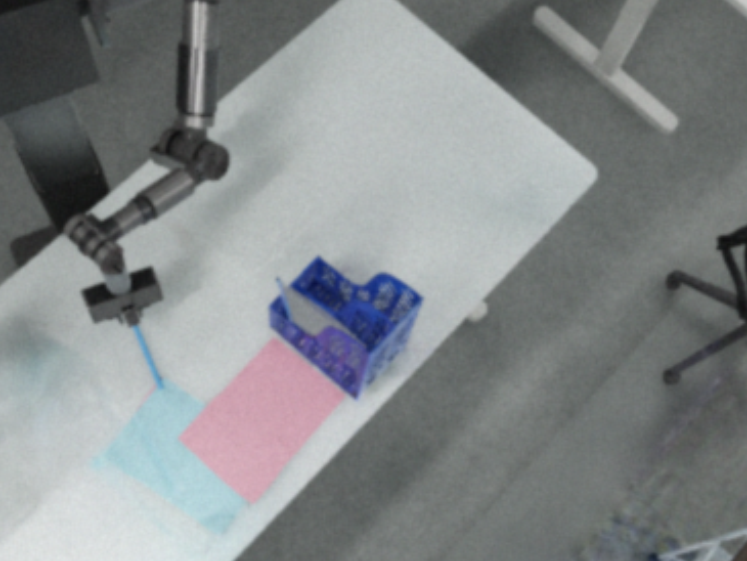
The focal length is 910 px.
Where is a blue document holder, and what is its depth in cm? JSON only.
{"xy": [377, 353], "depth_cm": 180.5}
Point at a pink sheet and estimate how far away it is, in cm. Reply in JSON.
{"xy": [256, 416], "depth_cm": 199.5}
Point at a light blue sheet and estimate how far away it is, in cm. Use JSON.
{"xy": [160, 428], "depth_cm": 196.3}
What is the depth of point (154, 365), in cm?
199.3
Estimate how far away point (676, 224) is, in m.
3.138
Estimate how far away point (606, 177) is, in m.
3.157
